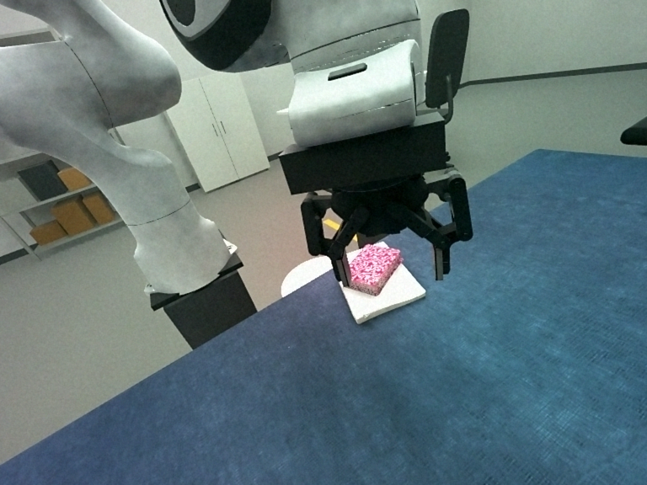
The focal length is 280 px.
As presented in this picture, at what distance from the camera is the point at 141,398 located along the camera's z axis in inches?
13.68

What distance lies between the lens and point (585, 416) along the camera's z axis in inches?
9.21

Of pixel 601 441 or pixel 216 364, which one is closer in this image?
pixel 601 441

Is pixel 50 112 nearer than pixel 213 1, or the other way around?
pixel 213 1

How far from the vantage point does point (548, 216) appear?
1.525 ft

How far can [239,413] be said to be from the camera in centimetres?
30.4

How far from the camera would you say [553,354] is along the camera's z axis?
0.281m

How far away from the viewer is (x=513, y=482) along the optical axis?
0.211 meters

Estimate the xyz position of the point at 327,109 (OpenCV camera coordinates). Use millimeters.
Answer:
(2, -65, 137)

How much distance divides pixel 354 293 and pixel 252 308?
10.83 inches

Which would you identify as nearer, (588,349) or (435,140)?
(435,140)

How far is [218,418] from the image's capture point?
0.999 feet

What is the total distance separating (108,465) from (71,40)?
499 mm

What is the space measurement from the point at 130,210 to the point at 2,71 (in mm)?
196

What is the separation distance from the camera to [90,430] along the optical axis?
32.7cm

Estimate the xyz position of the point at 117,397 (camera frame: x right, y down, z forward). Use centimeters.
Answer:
(-26.0, 19.6, 35.7)

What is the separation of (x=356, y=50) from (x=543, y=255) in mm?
394

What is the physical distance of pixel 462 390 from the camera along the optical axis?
27.2 centimetres

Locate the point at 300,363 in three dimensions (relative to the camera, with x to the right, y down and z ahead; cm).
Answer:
(-2.8, 14.5, 33.8)

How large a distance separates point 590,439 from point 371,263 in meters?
0.269

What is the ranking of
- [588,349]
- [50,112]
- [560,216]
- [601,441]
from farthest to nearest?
[560,216]
[50,112]
[588,349]
[601,441]

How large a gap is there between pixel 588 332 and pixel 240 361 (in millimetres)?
389

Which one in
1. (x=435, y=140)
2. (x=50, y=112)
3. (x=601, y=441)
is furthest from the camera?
(x=50, y=112)
